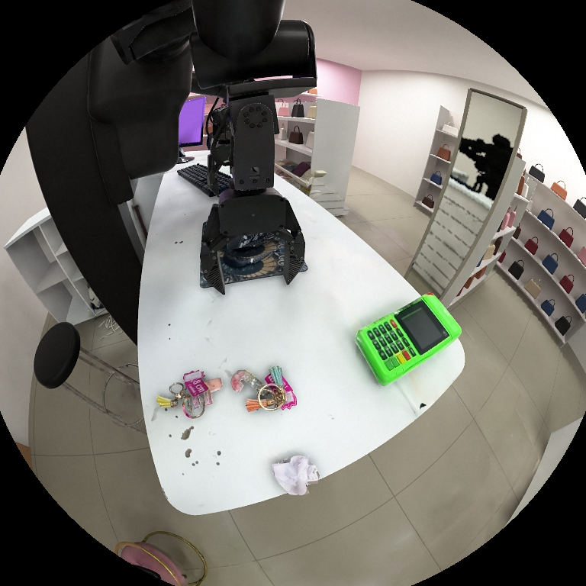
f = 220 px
distance from camera to the spot at pixel x=244, y=449 - 7.2 inches.
range the green card terminal @ x=427, y=333 to the spot at pixel x=486, y=204 - 35.2 inches.
camera range to the green card terminal @ x=427, y=333 - 9.3 inches.
the key chain @ x=275, y=383 camera range - 8.9 inches.
camera depth of the spot at pixel x=299, y=342 - 10.9 inches.
further back: the spot at pixel x=259, y=113 or the spot at pixel x=332, y=426 - The spot at pixel x=332, y=426.
the spot at pixel x=204, y=392 camera depth - 8.5 inches.
the spot at pixel x=486, y=204 z-depth - 24.7 inches.
